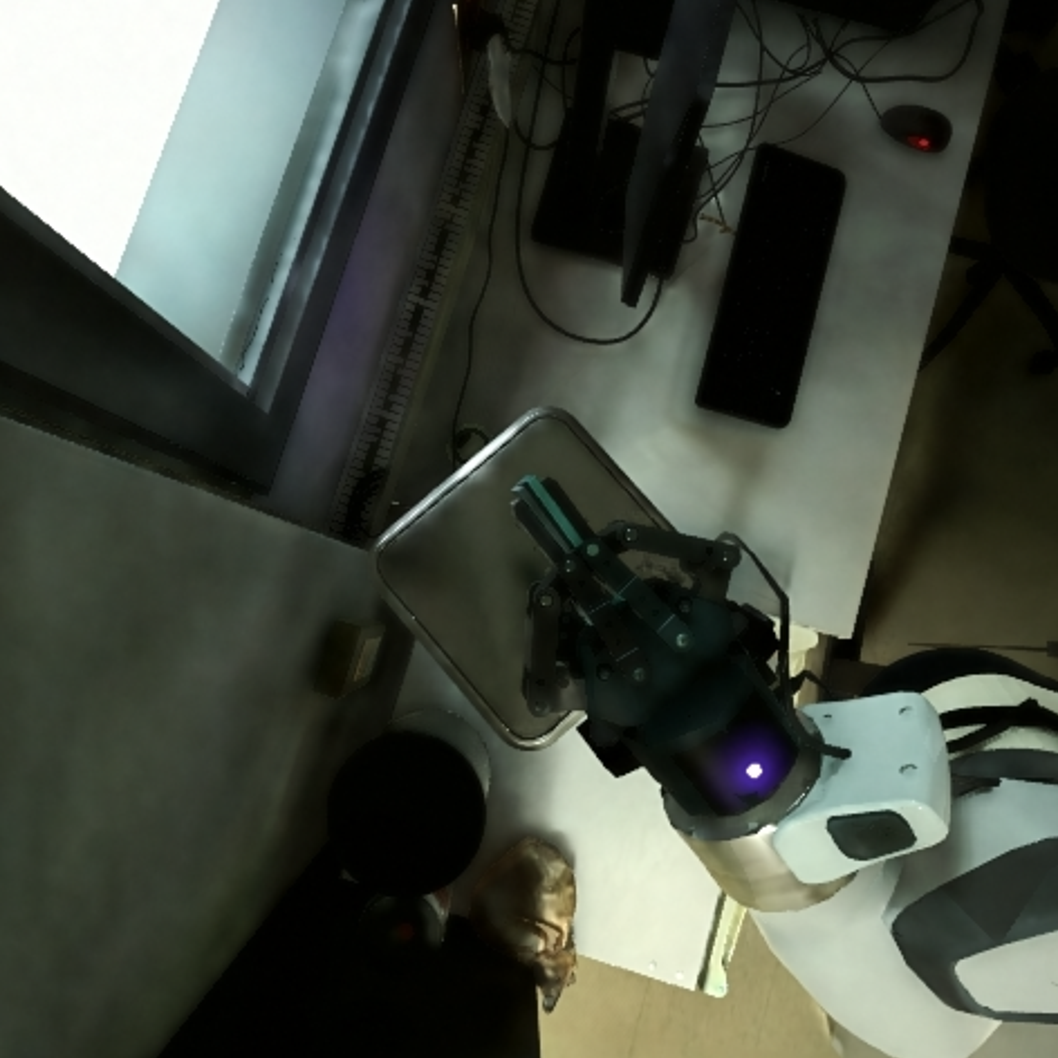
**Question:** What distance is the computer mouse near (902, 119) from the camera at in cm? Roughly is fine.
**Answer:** 98

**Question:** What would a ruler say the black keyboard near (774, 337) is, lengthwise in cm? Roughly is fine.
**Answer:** 44

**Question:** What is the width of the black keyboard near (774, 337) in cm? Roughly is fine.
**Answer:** 16

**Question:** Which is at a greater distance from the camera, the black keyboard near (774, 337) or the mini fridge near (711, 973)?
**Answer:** black keyboard

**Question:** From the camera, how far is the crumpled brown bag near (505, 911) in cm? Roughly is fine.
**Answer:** 71

